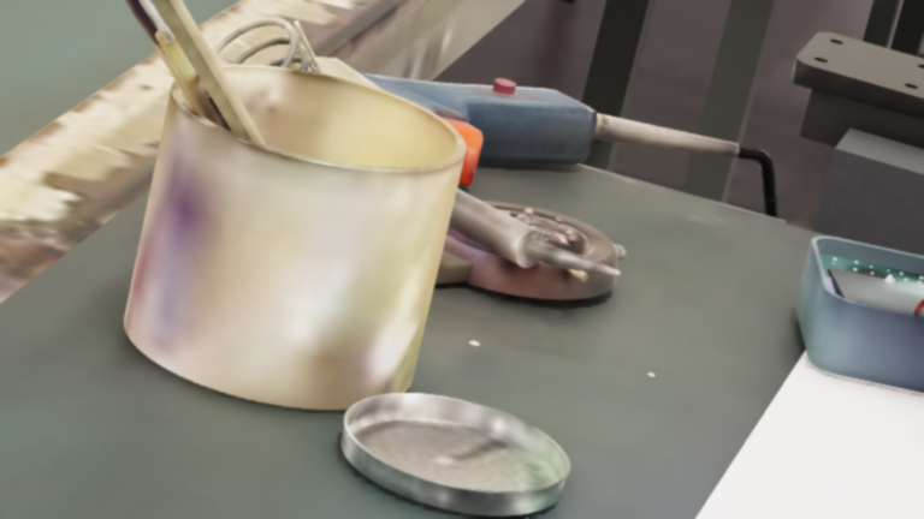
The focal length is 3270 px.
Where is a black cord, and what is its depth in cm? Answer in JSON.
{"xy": [765, 162], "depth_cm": 129.2}
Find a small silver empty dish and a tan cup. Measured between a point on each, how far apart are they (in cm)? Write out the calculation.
Small silver empty dish: pixel (404, 452), depth ≈ 93.7 cm
Tan cup: pixel (278, 312), depth ≈ 94.0 cm
Difference in the image plane ≈ 5.4 cm
Depth difference = 94.0 − 93.7 = 0.3 cm
Total distance = √(difference in the image plane² + depth difference²) = √(5.4² + 0.3²) = 5.4 cm
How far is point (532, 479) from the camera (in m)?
0.939
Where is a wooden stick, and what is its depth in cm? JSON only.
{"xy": [187, 36], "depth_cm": 89.2}
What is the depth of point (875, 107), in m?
1.385
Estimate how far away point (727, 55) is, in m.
2.543
